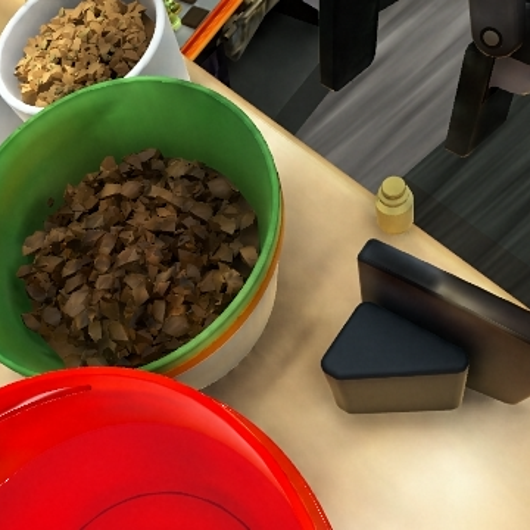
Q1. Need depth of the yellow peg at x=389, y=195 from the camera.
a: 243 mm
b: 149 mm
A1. a: 243 mm

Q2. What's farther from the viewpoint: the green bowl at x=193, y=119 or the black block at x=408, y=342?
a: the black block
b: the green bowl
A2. b: the green bowl

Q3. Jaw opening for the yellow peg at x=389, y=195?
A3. 14 mm

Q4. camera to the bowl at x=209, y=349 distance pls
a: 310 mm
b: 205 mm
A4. b: 205 mm

